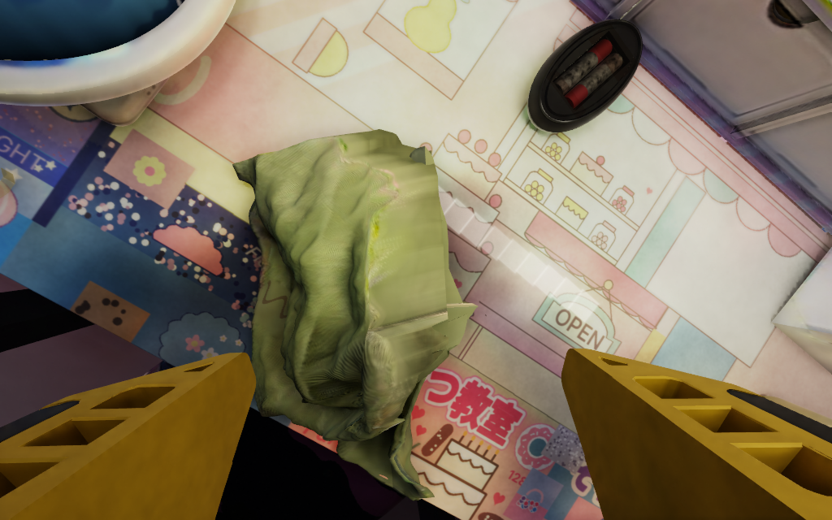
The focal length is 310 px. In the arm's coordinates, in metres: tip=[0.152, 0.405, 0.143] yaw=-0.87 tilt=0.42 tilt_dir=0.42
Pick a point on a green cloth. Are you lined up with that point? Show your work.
Green cloth: pixel (372, 341)
Where the gripper would land: (397, 319)
Gap right in the picture ≈ -0.012 m
Gap up in the picture ≈ -0.005 m
Picture right, in the arm's axes = (cos(yaw), sin(yaw)) = (cos(-0.87), sin(-0.87)) = (0.645, -0.764)
Picture up, in the arm's axes = (-sin(yaw), cos(yaw)) = (0.764, 0.645)
Move = gap right × picture right + gap up × picture up = -0.012 × (0.645, -0.764) + (-0.005) × (0.764, 0.645) = (-0.012, 0.006) m
New position = tip + move = (0.152, 0.405) + (-0.012, 0.006) = (0.140, 0.411) m
Length of the move = √((-0.012)² + 0.006²) = 0.013 m
Lined up (within 0.02 m)? 0.013 < 0.02, so yes
